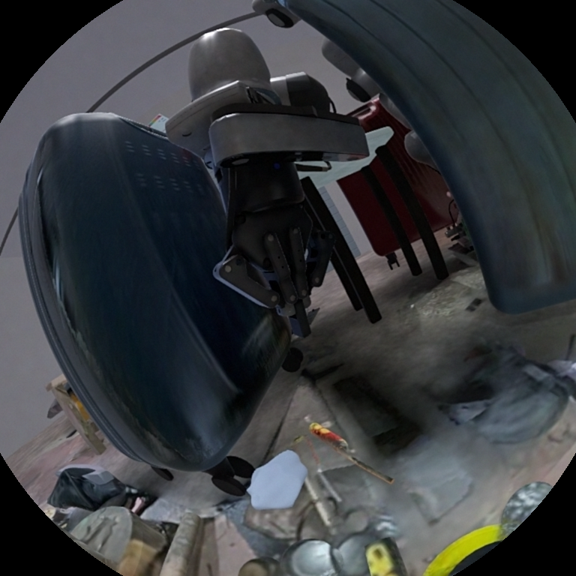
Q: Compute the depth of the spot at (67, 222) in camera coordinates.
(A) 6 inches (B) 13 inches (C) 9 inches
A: (A)
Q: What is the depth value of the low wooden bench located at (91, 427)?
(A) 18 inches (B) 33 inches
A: (A)
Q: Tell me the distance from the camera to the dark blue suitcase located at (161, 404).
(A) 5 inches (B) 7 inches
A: (B)
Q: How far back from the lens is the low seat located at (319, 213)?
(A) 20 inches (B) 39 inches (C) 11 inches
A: (A)
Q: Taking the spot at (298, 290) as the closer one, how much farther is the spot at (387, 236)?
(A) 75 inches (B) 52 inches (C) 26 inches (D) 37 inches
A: (C)
